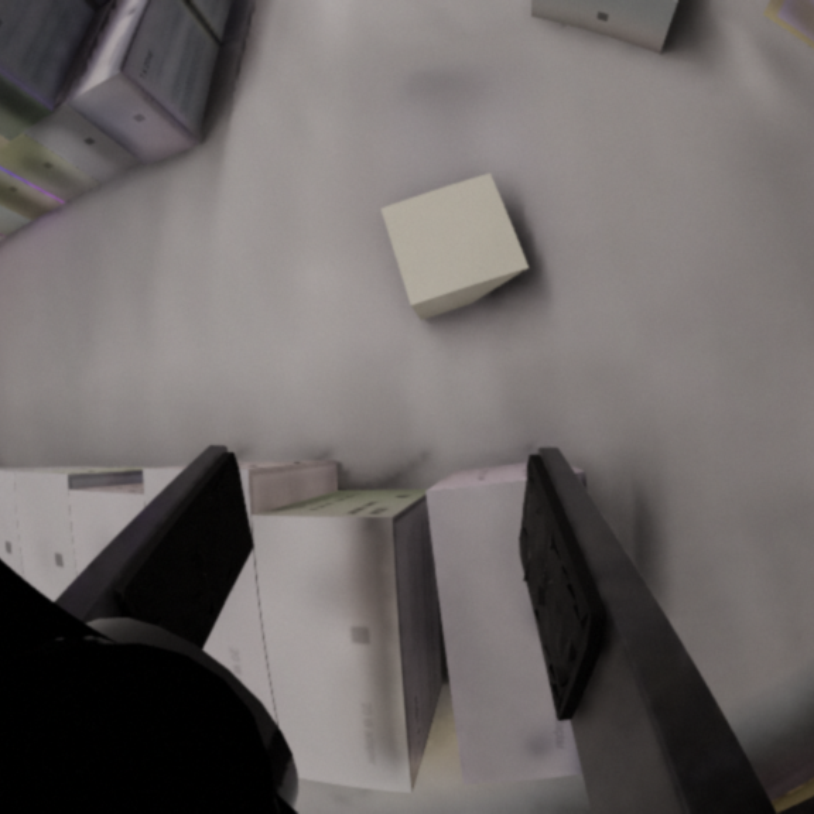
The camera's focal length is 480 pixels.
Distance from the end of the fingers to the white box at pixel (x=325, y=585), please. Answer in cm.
I estimate 5.1 centimeters.

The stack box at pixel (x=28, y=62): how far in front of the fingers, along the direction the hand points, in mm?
That'd be 117 millimeters.

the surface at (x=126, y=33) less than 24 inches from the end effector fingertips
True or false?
True

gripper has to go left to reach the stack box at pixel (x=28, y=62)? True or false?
True

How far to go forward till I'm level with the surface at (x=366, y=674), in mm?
Approx. 8 millimeters.

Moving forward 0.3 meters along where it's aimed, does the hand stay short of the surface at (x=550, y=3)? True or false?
False

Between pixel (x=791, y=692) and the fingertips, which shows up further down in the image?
In the image, pixel (x=791, y=692) appears further down.

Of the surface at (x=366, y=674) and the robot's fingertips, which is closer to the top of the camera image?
The robot's fingertips are nearer the top of the camera image than the surface at (x=366, y=674).

